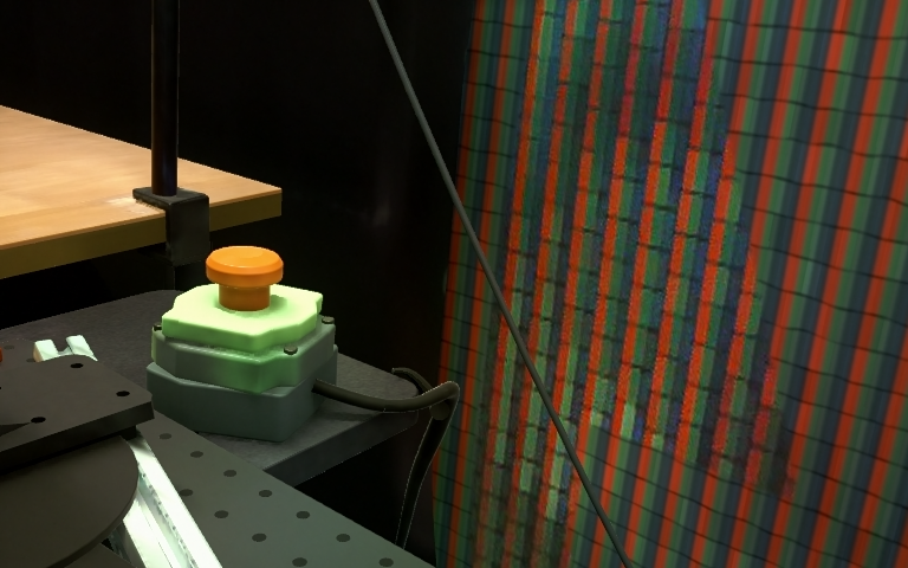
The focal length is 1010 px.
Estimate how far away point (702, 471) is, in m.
1.06
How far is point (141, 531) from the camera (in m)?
0.39
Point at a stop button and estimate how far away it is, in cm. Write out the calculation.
Pixel: (251, 352)
Endpoints: (176, 299), (314, 412)
Size in the image = sqrt((314 - 176)^2 + (412 - 299)^2) = 178 px
True size: about 9.8 cm
Distance = focal length * true size / size in the image = 1010 * 9.8 / 178 = 55.6 cm
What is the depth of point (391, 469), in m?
1.24
